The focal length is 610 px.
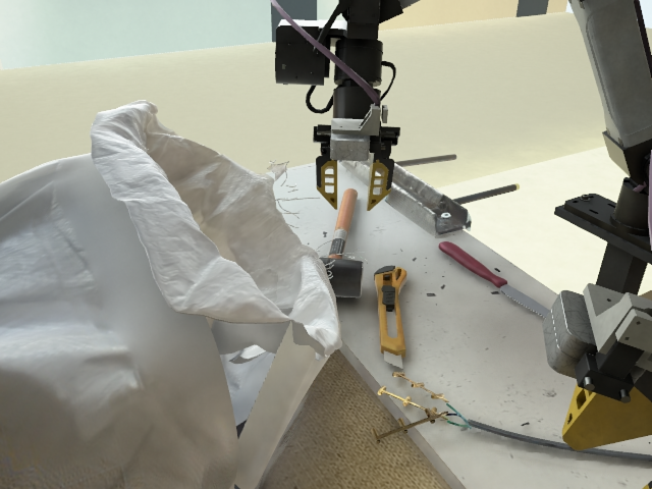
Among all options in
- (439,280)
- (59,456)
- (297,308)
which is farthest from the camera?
(439,280)

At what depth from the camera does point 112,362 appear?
0.386 metres

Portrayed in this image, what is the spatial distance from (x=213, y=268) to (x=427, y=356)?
0.286 metres

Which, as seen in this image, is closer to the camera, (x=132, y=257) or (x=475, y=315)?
(x=132, y=257)

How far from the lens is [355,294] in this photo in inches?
26.47

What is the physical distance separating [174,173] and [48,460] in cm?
38.3

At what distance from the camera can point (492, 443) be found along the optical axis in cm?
51.0

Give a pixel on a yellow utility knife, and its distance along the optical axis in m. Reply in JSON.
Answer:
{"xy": [382, 280], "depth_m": 0.702}

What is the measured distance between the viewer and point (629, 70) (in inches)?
27.93

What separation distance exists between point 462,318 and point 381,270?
0.113m

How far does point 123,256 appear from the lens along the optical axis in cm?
45.4

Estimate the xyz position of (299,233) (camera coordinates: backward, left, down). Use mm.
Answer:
(-820, 36, -14)

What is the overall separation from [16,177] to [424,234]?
1.629 ft

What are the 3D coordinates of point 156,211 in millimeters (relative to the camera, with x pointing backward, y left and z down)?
(-432, 121, -24)

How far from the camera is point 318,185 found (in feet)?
2.377

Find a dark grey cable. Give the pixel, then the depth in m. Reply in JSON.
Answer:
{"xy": [471, 424], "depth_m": 0.515}

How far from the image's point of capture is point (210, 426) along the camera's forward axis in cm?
39.7

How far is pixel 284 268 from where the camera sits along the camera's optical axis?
2.114ft

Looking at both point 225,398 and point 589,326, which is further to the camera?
point 225,398

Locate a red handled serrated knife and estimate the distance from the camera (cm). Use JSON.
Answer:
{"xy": [469, 263], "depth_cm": 74.1}
